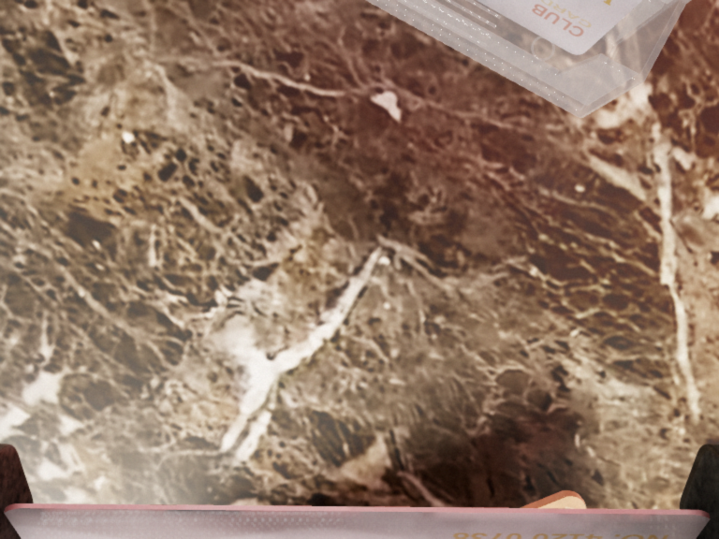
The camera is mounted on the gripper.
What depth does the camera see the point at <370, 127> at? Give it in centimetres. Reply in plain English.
Somewhere near 20.4 centimetres.
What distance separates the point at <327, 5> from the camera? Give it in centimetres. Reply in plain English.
About 20.0 centimetres.
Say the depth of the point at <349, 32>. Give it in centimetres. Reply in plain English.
Approximately 20.1 centimetres.
